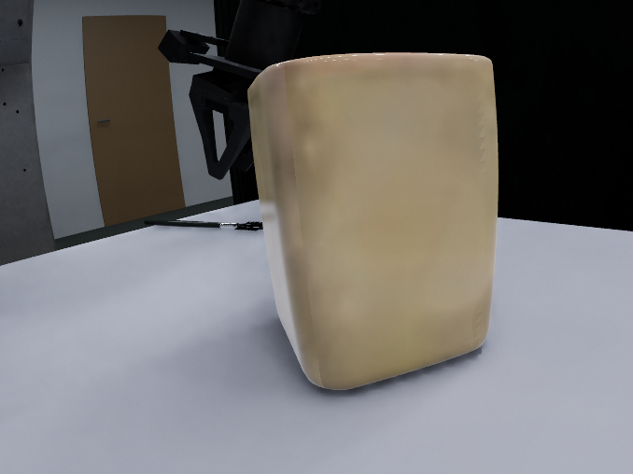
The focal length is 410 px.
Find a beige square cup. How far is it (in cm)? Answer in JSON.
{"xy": [356, 188], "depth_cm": 11.4}
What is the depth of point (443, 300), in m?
0.130
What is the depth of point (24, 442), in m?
0.099
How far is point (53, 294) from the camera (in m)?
0.239
